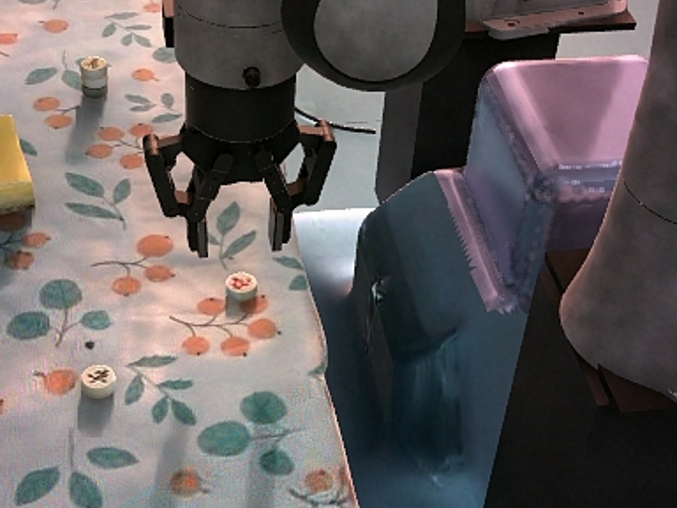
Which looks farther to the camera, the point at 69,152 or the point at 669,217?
the point at 69,152

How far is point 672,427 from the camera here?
36.67 inches

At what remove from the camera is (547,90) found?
45.60 inches

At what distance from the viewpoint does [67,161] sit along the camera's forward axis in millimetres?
1062

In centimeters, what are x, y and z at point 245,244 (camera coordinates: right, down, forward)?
(-7.4, -0.8, 99.2)

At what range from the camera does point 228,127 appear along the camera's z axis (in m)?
0.82

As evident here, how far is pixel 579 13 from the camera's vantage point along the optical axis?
128.6cm

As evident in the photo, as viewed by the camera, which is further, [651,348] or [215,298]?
[215,298]

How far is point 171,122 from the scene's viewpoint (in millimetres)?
1112

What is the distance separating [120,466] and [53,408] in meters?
0.07

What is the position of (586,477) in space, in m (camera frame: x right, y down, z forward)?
(0.187, 0.169, 0.954)

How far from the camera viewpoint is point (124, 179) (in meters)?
1.05

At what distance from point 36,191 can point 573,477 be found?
1.610 feet

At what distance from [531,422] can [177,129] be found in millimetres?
399

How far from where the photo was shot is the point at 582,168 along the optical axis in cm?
107.5

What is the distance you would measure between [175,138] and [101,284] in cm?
15.7

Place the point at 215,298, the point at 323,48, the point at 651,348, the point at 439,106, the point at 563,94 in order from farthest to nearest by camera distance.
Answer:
the point at 439,106 > the point at 563,94 > the point at 215,298 > the point at 651,348 > the point at 323,48

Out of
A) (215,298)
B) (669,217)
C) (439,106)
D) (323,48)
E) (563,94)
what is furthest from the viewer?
(439,106)

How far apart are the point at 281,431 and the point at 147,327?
14.0 cm

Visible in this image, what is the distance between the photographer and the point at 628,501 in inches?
38.84

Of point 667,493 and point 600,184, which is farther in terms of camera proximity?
point 600,184

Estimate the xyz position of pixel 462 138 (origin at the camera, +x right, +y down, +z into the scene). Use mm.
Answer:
(135, -126, 1361)

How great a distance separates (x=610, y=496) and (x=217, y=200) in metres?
0.39
